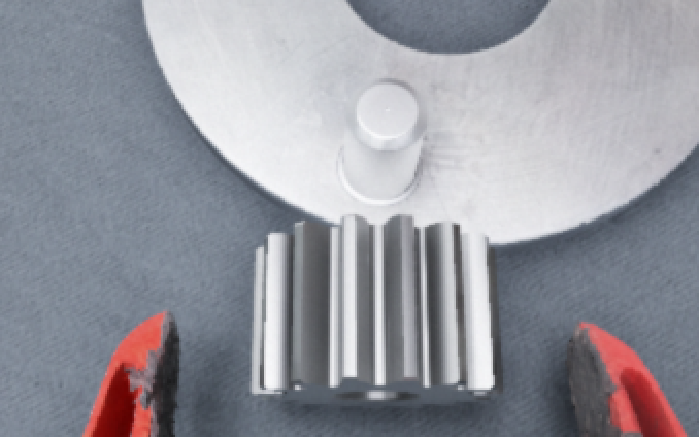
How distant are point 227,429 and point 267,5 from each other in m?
0.091

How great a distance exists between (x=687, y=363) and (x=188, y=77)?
11.8 cm

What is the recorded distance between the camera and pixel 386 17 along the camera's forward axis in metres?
0.181

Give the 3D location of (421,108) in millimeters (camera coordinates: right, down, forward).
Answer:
(12, -19, 137)

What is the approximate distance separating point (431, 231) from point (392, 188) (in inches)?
1.17

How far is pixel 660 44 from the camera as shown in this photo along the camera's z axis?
0.562ft

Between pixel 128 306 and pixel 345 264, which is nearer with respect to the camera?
pixel 345 264

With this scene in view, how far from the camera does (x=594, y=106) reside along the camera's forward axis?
166 millimetres

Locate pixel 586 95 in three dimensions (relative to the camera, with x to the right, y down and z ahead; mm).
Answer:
(50, -26, 167)

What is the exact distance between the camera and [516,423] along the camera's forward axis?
152 mm

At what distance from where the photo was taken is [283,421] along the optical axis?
0.151m

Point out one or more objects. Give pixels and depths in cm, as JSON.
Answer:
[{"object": "silver gear", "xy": [320, 345], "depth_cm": 11.8}]

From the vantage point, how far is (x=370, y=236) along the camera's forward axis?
0.124 metres

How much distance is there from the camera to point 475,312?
0.410 ft

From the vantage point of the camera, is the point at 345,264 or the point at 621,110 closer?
the point at 345,264

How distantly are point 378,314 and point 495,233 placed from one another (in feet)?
0.148

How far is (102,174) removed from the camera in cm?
16.7
